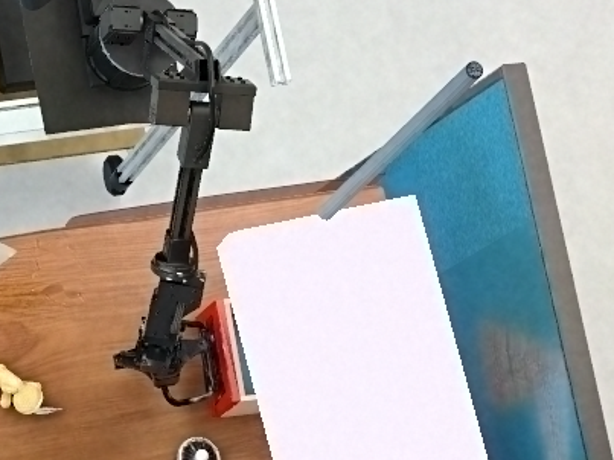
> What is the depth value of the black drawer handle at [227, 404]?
14.7 feet
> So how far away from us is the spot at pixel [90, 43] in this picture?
14.9 feet
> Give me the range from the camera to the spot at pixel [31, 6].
13.8 feet
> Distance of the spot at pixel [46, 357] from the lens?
14.8 feet
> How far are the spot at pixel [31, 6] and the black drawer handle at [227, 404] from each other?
1.8 feet
